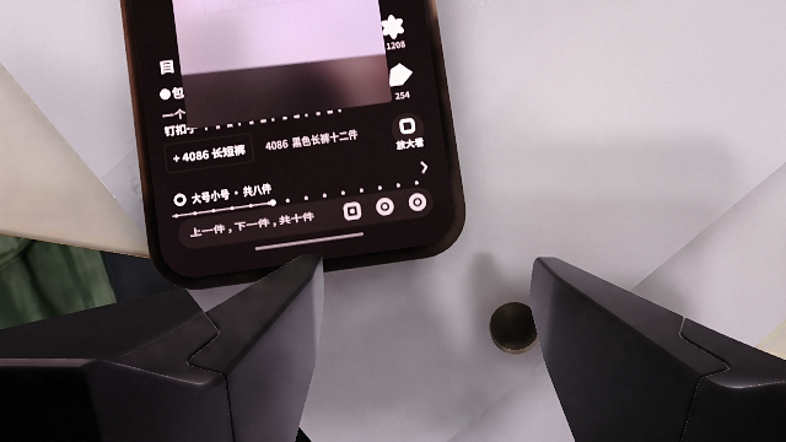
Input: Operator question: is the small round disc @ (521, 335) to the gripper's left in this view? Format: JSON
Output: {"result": false}
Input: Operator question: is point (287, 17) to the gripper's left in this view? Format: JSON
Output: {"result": true}
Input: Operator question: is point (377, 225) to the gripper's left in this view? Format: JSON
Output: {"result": true}
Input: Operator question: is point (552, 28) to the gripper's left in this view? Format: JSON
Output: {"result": false}
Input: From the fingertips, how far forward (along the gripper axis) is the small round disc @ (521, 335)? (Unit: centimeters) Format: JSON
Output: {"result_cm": 2.3}
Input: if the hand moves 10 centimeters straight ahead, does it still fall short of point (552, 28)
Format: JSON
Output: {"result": false}
